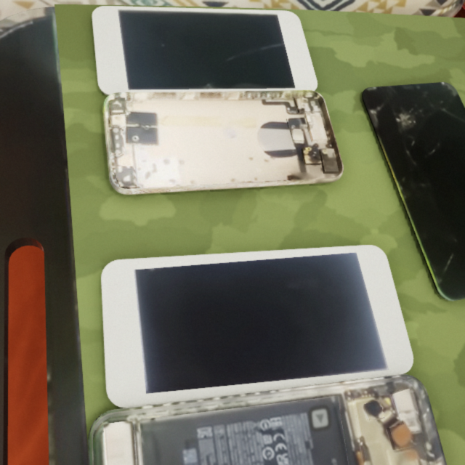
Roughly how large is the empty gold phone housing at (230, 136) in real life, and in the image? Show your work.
Real size ≈ 14.0 cm
Endpoints: (106, 144), (333, 131)
Size in pixels = √((333 - 106)² + (144 - 131)²) = 227 px
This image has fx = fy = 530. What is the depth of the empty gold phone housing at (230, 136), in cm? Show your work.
Distance = focal length × real size / size in pixels = 530 × 14.0 / 227 = 32.7 cm
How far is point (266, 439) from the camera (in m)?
0.25
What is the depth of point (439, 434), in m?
0.27
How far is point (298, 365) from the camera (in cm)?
26.9
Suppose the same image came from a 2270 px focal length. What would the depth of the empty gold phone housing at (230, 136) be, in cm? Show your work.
Distance = focal length × real size / size in pixels = 2270 × 14.0 / 227 = 140.0 cm
